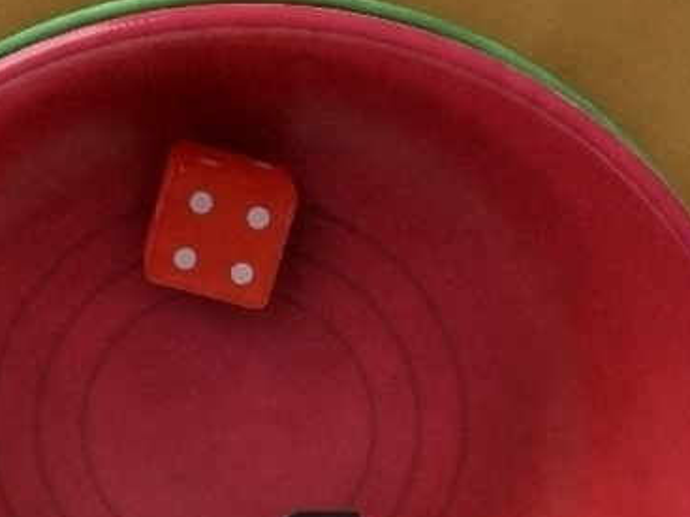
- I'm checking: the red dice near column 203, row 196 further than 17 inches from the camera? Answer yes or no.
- No.
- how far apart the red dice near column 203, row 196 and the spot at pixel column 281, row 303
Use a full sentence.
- The real-world distance between the red dice near column 203, row 196 and the spot at pixel column 281, row 303 is approximately 1.1 inches.
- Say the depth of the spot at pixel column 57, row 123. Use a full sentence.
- Seen from the camera, the spot at pixel column 57, row 123 lies at a depth of 10.0 inches.
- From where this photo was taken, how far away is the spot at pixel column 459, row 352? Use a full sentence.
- The range from the camera to the spot at pixel column 459, row 352 is 10.6 inches.
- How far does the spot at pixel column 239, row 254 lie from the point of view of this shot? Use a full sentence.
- Along the camera's viewing axis, the spot at pixel column 239, row 254 is 9.6 inches out.
